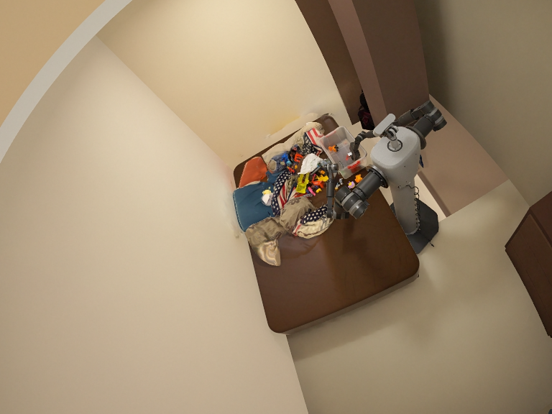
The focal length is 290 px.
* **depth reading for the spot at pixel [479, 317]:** 1.71 meters.
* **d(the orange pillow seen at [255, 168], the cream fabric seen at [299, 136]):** 0.55 meters.
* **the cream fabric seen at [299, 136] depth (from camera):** 2.72 meters.
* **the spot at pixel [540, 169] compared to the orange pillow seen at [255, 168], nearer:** The spot at pixel [540, 169].
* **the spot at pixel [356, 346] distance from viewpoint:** 2.09 meters.
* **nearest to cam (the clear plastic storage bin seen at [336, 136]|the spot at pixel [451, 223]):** The spot at pixel [451, 223].
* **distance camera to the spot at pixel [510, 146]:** 1.80 meters.
